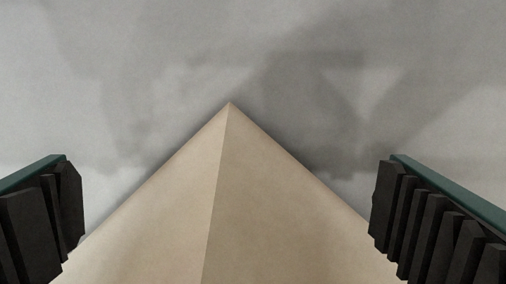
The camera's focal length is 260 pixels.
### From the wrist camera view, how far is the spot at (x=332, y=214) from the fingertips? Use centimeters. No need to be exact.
That's about 4 centimeters.

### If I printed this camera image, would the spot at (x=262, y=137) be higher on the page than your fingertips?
Yes.

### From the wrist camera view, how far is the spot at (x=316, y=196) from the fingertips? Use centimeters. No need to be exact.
That's about 3 centimeters.

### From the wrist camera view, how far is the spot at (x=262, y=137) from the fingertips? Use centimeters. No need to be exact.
That's about 2 centimeters.

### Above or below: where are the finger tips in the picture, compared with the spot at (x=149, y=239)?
In the picture, the finger tips are above the spot at (x=149, y=239).

